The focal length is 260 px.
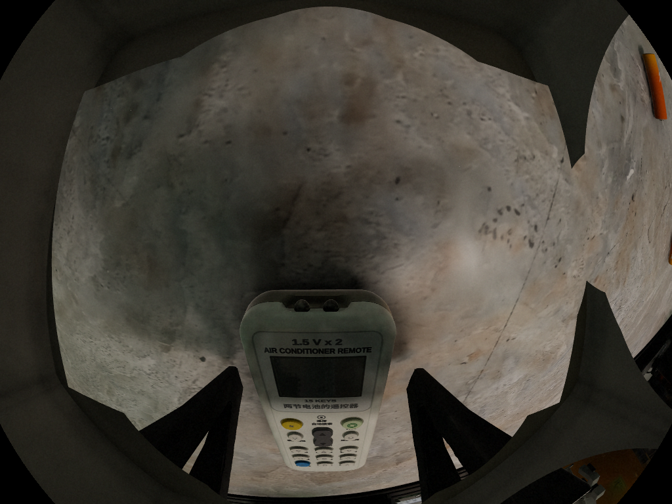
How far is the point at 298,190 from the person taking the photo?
7.8 centimetres

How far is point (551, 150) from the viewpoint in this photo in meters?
0.072

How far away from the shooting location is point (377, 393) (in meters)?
0.085

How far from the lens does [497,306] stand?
99 millimetres

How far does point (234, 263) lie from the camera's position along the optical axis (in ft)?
0.285

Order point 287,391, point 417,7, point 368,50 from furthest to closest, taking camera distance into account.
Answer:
point 287,391 → point 368,50 → point 417,7

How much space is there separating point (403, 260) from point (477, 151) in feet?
0.150

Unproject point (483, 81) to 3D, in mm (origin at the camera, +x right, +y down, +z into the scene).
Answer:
(49, -57, 63)

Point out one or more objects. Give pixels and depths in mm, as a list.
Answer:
- remote control (299, 371): 78 mm

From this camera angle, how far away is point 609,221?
3.31 inches

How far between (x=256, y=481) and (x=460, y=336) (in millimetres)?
259

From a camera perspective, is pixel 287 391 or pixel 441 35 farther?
pixel 287 391

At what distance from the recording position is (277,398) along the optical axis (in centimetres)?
8.4

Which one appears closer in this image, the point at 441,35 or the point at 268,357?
the point at 441,35

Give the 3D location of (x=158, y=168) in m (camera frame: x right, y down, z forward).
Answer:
(-0.061, -0.029, 0.072)

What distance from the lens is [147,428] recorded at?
0.046 meters

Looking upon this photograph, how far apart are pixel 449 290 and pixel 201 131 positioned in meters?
0.105

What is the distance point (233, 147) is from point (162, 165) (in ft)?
0.091
